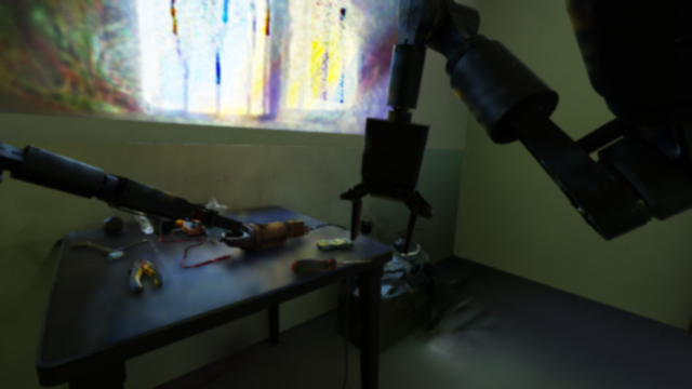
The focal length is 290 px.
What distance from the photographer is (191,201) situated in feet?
4.021

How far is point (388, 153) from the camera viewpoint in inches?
17.68

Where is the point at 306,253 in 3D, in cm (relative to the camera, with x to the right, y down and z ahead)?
(-11.3, 16.9, 83.7)

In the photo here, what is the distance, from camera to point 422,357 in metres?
1.467

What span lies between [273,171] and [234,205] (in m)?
0.249

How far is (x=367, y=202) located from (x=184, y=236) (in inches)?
46.65

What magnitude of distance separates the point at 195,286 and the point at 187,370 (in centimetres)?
99.4

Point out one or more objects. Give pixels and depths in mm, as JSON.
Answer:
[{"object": "dark gear cover", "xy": [111, 230], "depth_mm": 915}, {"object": "socket wrench", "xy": [114, 253], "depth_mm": 747}]

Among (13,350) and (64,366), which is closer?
(64,366)

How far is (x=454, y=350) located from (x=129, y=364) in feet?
4.862

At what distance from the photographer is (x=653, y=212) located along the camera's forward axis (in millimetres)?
234

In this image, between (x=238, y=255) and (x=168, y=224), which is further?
(x=238, y=255)

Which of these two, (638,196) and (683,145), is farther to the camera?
(638,196)

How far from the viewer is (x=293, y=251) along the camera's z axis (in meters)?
0.850

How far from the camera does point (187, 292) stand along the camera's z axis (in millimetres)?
605

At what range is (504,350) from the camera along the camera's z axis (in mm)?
1533

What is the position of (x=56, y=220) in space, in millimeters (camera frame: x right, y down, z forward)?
(-957, 88, 966)

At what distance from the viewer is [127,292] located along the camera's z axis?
597 millimetres
